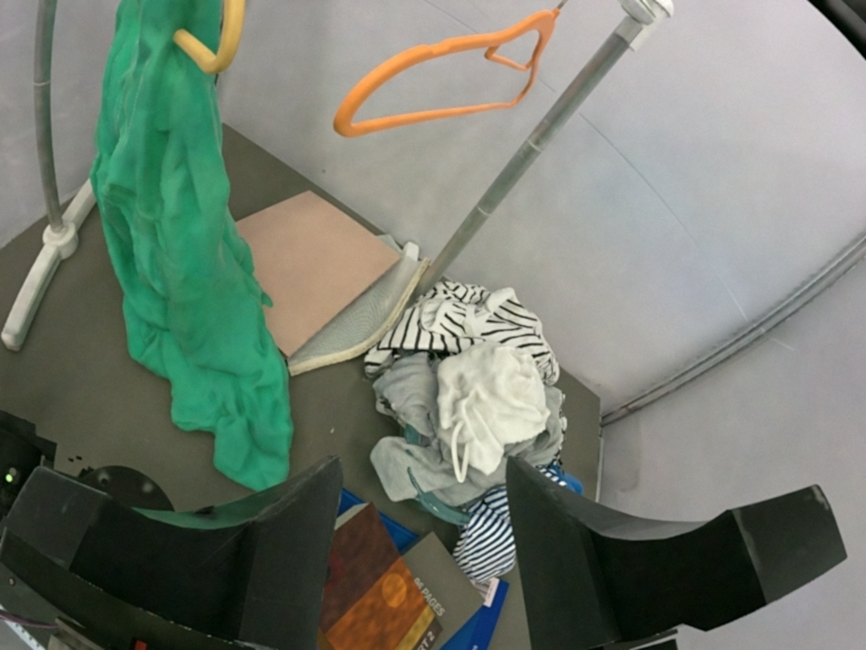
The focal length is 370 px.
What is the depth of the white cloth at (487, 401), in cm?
42.9
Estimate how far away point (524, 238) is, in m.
0.659
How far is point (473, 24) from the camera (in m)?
0.443
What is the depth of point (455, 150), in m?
0.595
